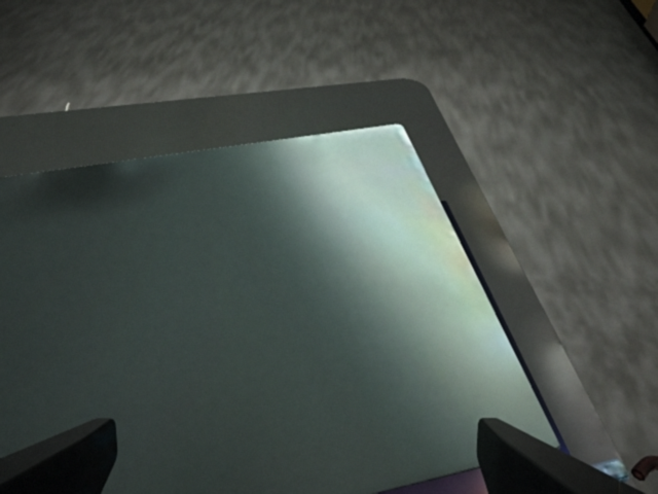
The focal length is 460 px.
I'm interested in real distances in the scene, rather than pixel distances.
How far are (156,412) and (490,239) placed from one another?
354 mm

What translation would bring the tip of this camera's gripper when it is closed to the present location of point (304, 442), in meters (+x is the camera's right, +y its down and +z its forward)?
(-0.003, 0.043, 0.101)

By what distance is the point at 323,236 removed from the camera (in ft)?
0.94

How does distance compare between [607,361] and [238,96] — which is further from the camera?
[607,361]

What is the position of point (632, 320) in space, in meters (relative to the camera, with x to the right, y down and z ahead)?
(0.903, 0.218, 1.380)

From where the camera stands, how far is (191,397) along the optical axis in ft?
0.74

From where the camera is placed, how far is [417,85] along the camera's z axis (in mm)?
629

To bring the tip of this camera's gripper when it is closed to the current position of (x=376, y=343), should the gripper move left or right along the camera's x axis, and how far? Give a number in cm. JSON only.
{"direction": "right", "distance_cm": 3.3}

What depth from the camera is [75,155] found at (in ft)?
1.77

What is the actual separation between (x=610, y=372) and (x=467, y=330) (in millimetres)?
1283

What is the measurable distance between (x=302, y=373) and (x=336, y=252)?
0.253 ft

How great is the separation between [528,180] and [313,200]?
65.68 inches

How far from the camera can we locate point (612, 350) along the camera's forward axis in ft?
4.33

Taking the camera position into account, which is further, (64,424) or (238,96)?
(238,96)

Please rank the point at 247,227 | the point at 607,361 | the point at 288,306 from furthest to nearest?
the point at 607,361
the point at 247,227
the point at 288,306

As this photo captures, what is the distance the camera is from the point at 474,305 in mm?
257

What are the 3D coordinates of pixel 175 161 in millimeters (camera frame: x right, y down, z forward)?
(-108, -60, 326)

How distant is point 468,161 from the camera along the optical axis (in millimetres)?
1841

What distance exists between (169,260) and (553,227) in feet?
5.26

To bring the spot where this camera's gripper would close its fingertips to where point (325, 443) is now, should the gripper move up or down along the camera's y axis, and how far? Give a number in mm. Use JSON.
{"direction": "down", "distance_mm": 43}

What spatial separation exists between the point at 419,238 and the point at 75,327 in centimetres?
20.0

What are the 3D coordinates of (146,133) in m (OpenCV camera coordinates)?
(-0.222, -0.138, 0.565)

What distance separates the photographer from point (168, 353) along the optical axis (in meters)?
0.24

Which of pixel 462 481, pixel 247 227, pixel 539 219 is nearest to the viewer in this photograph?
pixel 462 481

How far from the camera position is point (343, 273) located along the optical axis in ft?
0.88

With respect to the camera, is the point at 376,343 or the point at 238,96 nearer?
the point at 376,343

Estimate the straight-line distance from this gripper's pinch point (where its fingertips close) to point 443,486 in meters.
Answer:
0.12
